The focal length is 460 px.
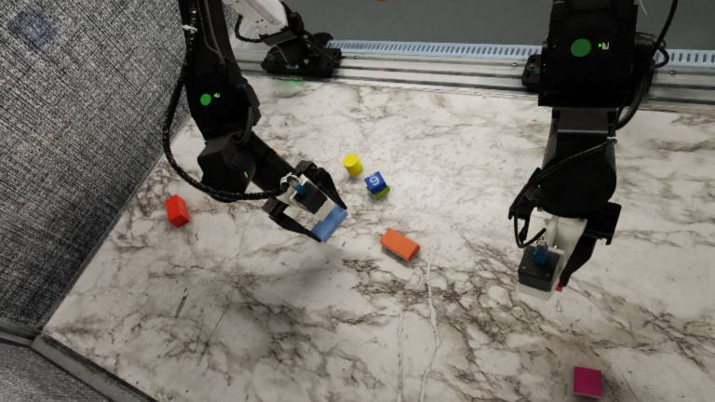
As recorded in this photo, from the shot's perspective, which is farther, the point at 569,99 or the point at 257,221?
the point at 257,221

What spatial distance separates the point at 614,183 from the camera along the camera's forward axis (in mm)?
357

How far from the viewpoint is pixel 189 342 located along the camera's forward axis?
30.85 inches

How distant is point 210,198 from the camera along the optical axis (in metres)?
0.951

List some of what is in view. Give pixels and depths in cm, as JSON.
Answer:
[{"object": "magenta block", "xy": [584, 381], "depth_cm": 55.5}, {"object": "orange-red block", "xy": [397, 245], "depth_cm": 73.4}, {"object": "red block", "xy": [181, 209], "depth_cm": 92.4}]

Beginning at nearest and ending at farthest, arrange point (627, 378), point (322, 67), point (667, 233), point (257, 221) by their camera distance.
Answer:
point (627, 378), point (667, 233), point (257, 221), point (322, 67)

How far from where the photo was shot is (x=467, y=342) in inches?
25.05

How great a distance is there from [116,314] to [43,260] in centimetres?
23.5

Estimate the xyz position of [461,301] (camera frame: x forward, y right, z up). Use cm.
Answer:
(67.0, 15.2, -14.6)

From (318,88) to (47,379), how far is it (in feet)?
2.463

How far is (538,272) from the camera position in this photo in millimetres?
412

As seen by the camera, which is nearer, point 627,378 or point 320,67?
point 627,378

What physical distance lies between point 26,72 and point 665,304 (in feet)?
3.677

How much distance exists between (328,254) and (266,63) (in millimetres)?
547

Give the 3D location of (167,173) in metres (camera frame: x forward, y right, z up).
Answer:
(1.039, -0.432, 0.062)

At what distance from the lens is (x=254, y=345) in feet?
2.431

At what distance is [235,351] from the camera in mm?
747

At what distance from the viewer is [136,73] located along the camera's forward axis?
106.1 cm
